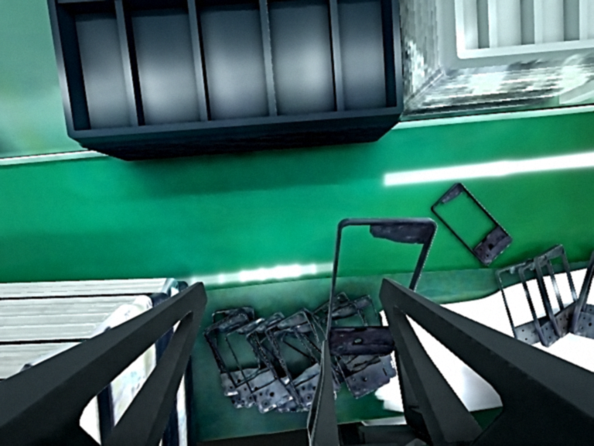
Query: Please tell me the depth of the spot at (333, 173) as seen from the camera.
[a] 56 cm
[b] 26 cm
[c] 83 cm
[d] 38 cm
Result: d
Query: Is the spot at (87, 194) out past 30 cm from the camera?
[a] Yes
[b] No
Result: a
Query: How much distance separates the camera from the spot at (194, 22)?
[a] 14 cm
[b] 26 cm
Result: b
